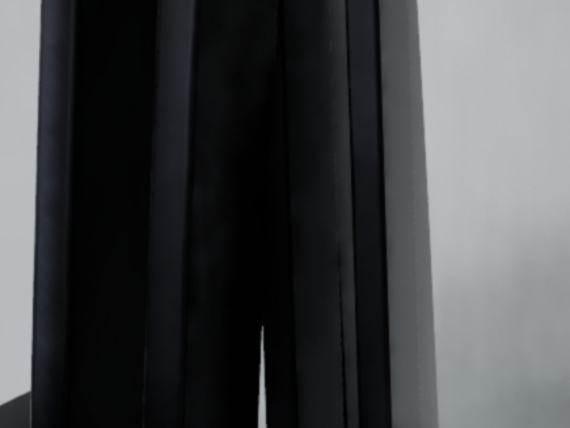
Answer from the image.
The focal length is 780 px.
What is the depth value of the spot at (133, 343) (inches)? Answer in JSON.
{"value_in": 3.7}
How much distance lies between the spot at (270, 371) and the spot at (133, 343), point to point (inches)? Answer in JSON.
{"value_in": 0.7}
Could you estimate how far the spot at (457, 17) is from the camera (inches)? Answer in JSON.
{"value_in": 12.0}
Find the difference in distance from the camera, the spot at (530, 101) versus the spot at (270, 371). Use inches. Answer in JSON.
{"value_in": 7.7}
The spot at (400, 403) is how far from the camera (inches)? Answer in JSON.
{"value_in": 4.2}
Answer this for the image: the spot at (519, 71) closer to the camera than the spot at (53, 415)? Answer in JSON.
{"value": false}
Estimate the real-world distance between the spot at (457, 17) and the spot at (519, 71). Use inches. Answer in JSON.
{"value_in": 1.3}
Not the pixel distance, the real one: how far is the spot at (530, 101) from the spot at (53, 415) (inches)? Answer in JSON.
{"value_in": 10.0}
